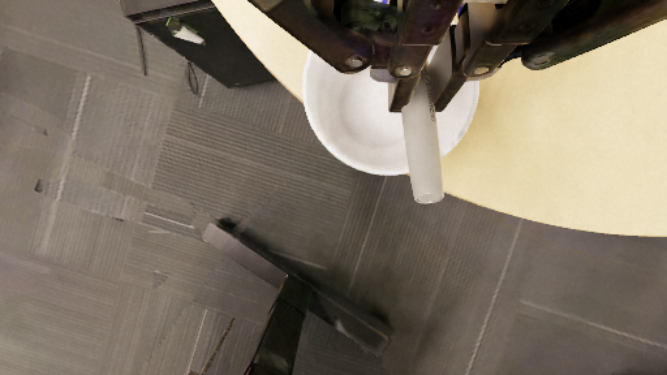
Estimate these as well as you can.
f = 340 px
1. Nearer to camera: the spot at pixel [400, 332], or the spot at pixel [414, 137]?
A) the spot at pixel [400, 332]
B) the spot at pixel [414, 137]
B
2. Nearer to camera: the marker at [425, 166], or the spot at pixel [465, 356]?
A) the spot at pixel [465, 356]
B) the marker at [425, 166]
B
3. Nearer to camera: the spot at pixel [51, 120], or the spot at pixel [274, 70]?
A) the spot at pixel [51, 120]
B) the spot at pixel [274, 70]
B
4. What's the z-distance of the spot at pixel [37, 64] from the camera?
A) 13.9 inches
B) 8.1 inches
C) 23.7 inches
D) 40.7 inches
D
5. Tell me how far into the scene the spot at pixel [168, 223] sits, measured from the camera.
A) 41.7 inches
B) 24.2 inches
A
